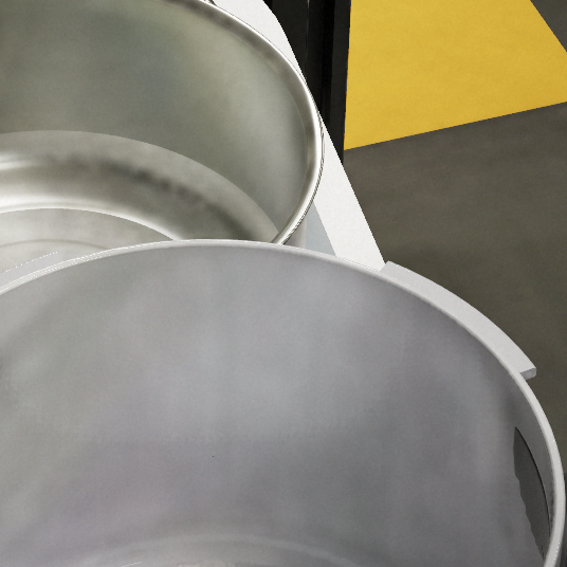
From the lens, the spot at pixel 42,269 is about 52 centimeters away.
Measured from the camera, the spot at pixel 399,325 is 52 centimeters away.
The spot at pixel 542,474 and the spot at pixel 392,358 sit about 5 centimeters from each other.
